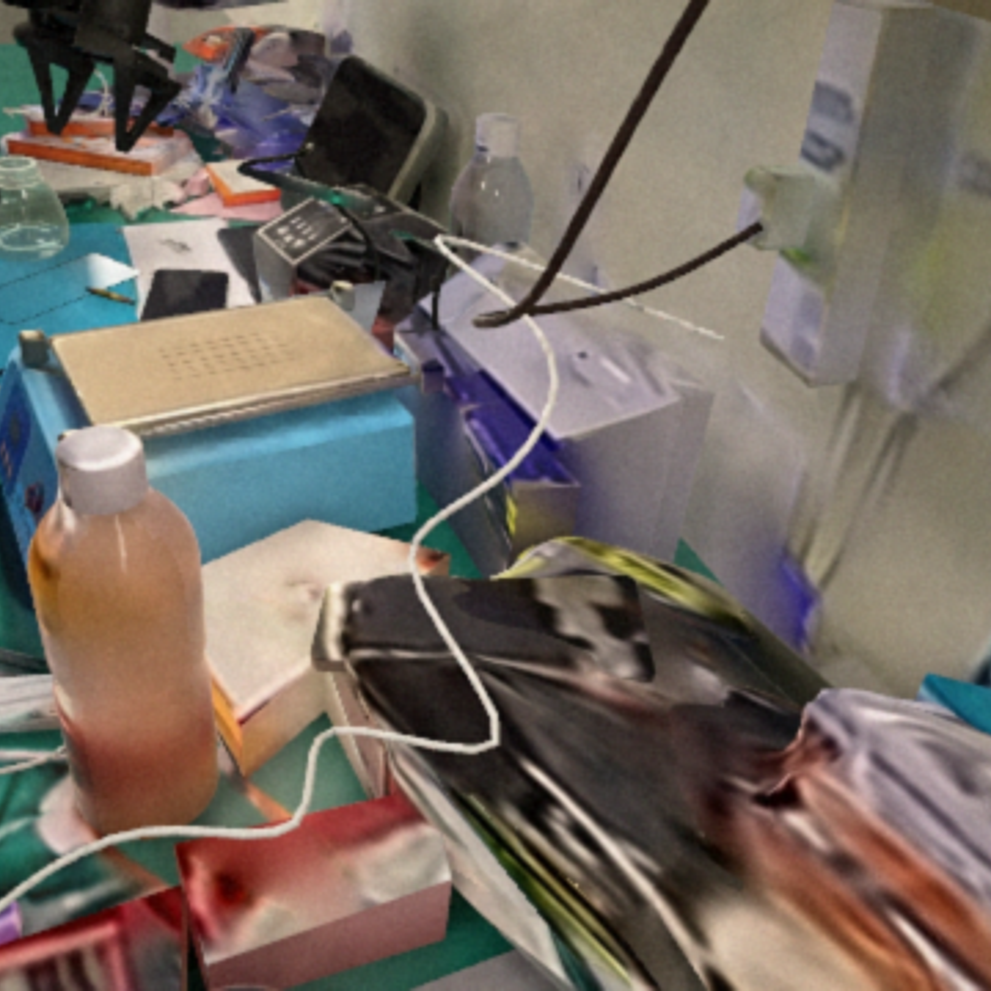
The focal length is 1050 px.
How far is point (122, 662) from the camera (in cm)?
42.2
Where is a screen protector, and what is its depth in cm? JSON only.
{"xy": [94, 268], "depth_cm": 99.2}
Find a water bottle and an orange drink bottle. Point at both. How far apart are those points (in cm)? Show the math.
Water bottle: pixel (485, 207), depth ≈ 74.5 cm
Orange drink bottle: pixel (97, 590), depth ≈ 40.2 cm
Offset across the image ≈ 28.9 cm
Depth offset = 74.5 - 40.2 = 34.3 cm
Distance = √(offset across the image² + depth offset²) = √(28.9² + 34.3²) = 44.9 cm
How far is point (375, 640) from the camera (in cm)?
49.3
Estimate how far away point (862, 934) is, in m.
0.40
